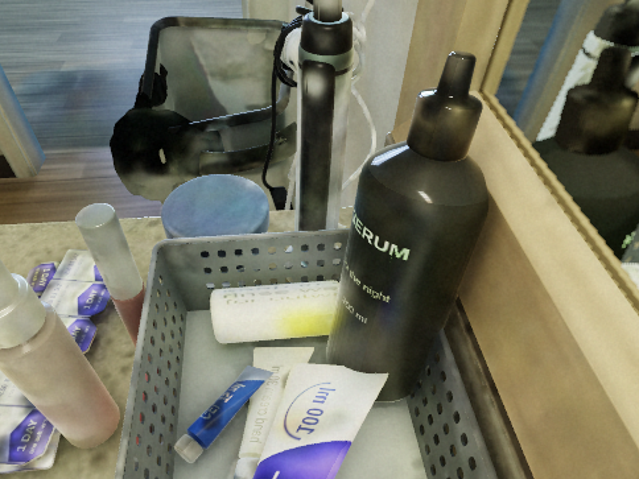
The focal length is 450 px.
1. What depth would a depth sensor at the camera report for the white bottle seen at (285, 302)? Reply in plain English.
Close to 26.3 centimetres.
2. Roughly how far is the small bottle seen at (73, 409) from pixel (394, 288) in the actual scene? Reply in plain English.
Just about 15.8 centimetres.
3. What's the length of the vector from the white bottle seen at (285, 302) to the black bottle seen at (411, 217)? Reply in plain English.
Roughly 11.2 centimetres.
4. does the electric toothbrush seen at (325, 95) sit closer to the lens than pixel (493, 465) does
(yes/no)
No
